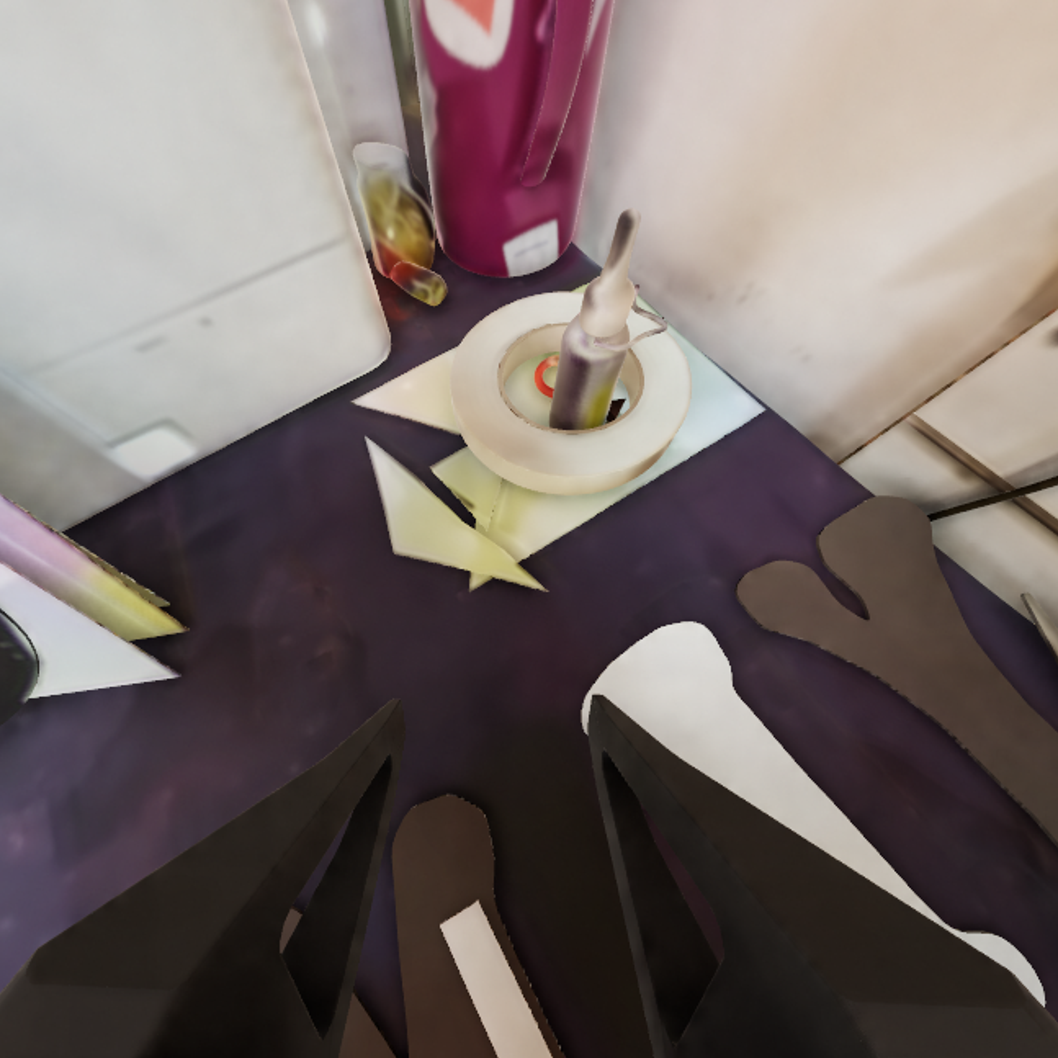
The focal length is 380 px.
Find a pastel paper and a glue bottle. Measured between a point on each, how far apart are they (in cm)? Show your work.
Pastel paper: at (471, 489), depth: about 21.8 cm
Glue bottle: at (574, 404), depth: about 19.6 cm
Offset in the image plane: about 6.7 cm
Depth offset = 21.8 - 19.6 = 2.2 cm
Distance = sqrt(offset in the image plane^2 + depth offset^2) = sqrt(6.7^2 + 2.2^2) = 7.1 cm
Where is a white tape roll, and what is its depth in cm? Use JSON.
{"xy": [509, 450], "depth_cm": 20.5}
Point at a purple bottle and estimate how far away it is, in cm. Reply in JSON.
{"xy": [489, 53], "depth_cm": 18.3}
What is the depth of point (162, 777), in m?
0.180
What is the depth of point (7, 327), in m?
0.148
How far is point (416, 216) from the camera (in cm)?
24.8
